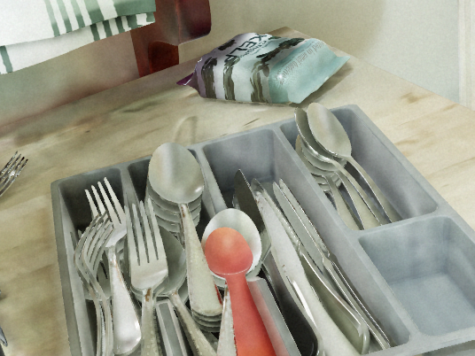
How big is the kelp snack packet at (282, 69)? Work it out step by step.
True size: about 13.3 cm
Opposite edges: (196, 63), (333, 74)
Size in the image = sqrt((333 - 196)^2 + (74 - 63)^2) = 137 px
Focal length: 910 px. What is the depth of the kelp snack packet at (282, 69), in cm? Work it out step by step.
Distance from the camera = focal length * true size / size in the image = 910 * 13.3 / 137 = 88.3 cm
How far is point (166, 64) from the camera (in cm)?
102.0
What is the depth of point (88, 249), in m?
0.656
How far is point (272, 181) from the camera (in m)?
0.748
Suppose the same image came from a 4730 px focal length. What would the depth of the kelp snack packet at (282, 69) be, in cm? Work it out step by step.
Distance from the camera = focal length * true size / size in the image = 4730 * 13.3 / 137 = 459.2 cm
